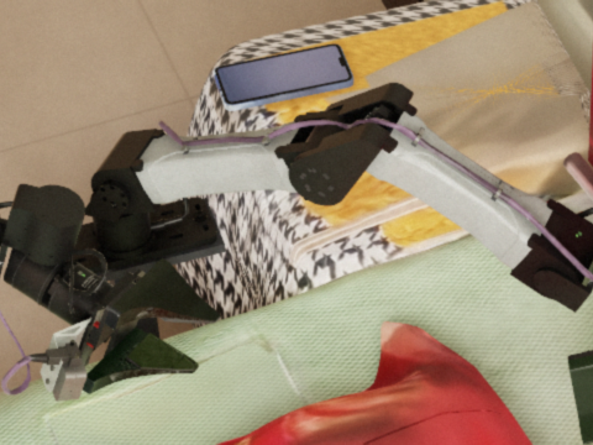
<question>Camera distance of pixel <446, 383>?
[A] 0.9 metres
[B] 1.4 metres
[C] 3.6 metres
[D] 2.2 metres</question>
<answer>D</answer>
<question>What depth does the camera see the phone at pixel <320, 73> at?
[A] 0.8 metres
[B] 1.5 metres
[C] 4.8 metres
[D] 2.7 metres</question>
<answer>D</answer>
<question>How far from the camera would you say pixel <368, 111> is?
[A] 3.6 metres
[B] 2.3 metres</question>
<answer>B</answer>
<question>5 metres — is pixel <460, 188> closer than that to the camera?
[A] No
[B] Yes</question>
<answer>B</answer>
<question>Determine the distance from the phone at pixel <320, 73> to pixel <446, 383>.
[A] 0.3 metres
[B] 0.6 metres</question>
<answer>B</answer>
